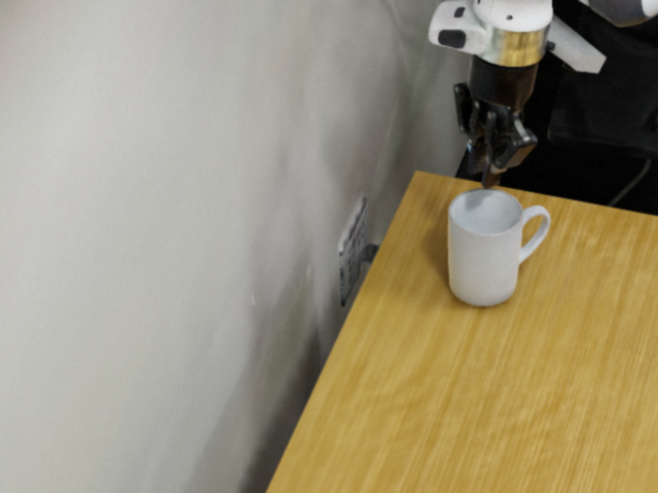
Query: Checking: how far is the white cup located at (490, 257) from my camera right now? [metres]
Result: 2.28 m.
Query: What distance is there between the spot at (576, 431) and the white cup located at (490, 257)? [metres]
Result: 0.24 m.
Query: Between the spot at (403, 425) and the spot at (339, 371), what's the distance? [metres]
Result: 0.11 m.
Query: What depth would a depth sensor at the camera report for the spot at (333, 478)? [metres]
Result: 2.14 m.
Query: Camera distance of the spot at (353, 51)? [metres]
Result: 2.73 m.
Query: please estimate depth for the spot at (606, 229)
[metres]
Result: 2.45 m.
